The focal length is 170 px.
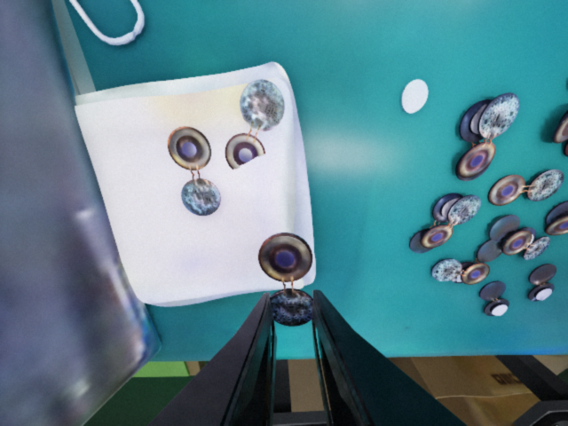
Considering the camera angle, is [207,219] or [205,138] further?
[207,219]

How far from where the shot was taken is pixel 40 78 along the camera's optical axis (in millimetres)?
80

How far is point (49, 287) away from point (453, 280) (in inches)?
11.68

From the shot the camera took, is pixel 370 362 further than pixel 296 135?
No

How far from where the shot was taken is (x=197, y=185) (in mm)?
111

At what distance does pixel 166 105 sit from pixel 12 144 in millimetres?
63

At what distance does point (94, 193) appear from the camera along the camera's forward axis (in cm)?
10.7

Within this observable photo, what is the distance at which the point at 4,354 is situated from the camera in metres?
0.08

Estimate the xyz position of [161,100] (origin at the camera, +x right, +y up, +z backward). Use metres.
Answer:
(-0.067, 0.061, -0.096)

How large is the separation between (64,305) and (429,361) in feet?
3.95

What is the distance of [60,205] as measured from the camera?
3.63 inches

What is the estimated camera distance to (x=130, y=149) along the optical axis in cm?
10.4

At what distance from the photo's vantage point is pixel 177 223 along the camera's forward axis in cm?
12.3

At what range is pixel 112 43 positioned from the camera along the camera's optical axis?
89 millimetres

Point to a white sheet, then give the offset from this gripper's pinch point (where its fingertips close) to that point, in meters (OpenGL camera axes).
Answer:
[189,258], offset (-0.076, 0.012, -0.043)

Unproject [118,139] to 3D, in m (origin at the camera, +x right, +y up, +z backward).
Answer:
(-0.096, 0.042, -0.101)

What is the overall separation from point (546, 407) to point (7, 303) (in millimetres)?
682
